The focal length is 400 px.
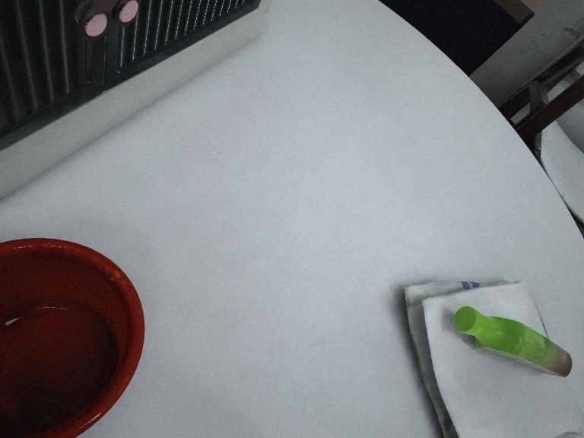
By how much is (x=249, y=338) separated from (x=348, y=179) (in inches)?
7.67

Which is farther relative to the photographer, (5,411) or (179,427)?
(179,427)

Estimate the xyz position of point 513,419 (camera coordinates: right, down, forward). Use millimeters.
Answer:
(184, 166, 331)

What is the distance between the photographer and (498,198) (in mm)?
503

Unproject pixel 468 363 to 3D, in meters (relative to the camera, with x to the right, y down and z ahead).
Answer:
(0.149, 0.122, 0.338)

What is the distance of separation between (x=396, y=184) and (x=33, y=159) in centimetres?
33.2

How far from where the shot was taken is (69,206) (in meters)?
0.282

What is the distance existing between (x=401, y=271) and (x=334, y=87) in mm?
229

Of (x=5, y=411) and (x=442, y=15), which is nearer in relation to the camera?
(x=5, y=411)

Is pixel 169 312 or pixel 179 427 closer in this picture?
pixel 179 427

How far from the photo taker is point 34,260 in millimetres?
191

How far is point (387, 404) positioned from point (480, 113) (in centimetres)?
45.2

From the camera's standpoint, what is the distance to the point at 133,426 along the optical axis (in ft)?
0.781

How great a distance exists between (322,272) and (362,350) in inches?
2.79

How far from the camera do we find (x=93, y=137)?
307 mm

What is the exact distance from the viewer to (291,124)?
1.351ft

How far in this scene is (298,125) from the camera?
415 mm

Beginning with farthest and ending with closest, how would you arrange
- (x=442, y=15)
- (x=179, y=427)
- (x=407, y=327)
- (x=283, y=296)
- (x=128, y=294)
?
(x=442, y=15) → (x=407, y=327) → (x=283, y=296) → (x=179, y=427) → (x=128, y=294)

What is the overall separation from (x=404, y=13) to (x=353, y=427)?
997mm

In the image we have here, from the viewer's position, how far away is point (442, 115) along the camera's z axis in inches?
21.23

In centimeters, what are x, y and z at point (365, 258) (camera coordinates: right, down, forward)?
(6.8, 3.6, 37.0)

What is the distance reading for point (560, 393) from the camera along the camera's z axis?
0.370m

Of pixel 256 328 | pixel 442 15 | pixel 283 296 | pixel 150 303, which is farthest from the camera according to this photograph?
pixel 442 15
